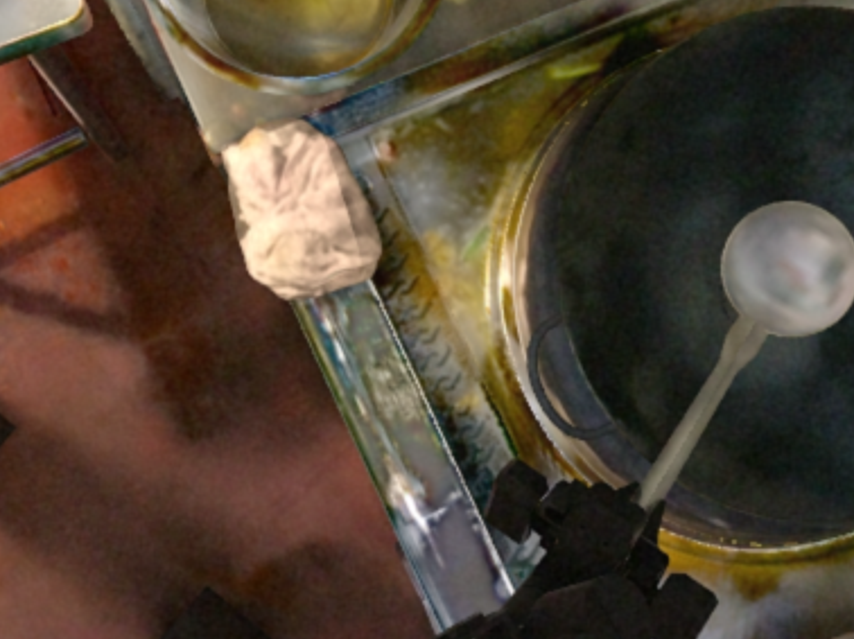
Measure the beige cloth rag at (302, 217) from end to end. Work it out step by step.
Real size: about 17.1 cm
Opposite edges: (273, 119), (325, 293)
Size in the image = sqrt((325 - 273)^2 + (293 - 119)^2) = 182 px
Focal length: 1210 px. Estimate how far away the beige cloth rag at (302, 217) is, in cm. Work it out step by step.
Distance = focal length * real size / size in the image = 1210 * 17.1 / 182 = 113.7 cm
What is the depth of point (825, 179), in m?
1.14
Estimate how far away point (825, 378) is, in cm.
112.2
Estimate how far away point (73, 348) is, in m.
1.88
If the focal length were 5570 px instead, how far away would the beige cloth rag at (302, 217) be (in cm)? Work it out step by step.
Distance = focal length * real size / size in the image = 5570 * 17.1 / 182 = 523.3 cm
